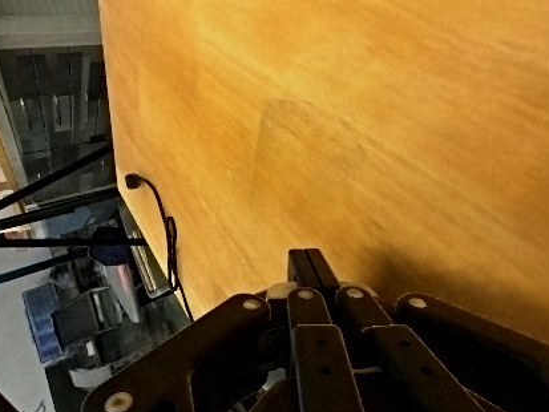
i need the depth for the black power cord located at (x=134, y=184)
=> approximately 0.499 metres
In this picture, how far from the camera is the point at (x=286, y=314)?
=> approximately 0.118 metres
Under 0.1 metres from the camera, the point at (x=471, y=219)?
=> no
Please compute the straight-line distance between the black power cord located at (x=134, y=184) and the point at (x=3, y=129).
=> approximately 0.875 metres
